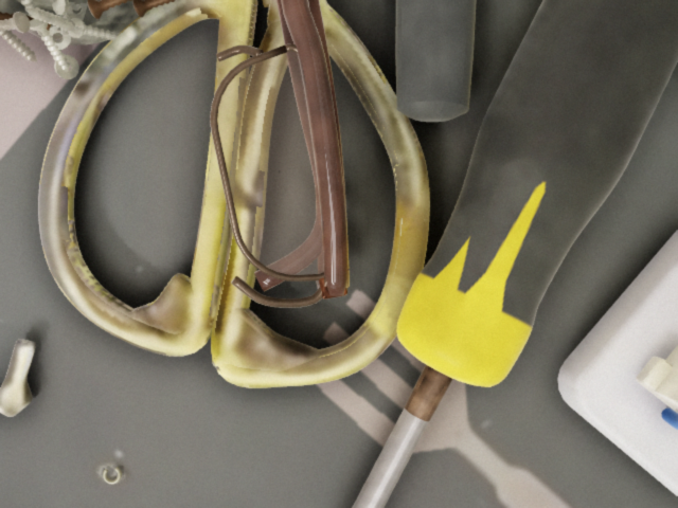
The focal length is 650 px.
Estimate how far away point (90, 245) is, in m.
0.188
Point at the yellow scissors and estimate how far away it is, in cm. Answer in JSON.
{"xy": [176, 319], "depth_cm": 17.5}
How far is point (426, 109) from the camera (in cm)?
16.6
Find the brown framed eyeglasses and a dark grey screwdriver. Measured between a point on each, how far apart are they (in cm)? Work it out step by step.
Brown framed eyeglasses: at (291, 86), depth ≈ 15.4 cm
Dark grey screwdriver: at (440, 44), depth ≈ 16.2 cm
Offset across the image ≈ 3.9 cm
Depth offset = 16.2 - 15.4 = 0.8 cm
Total distance = sqrt(offset across the image^2 + depth offset^2) = sqrt(3.9^2 + 0.8^2) = 4.0 cm
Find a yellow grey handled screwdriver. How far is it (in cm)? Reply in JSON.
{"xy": [549, 109], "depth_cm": 14.7}
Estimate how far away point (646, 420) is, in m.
0.162
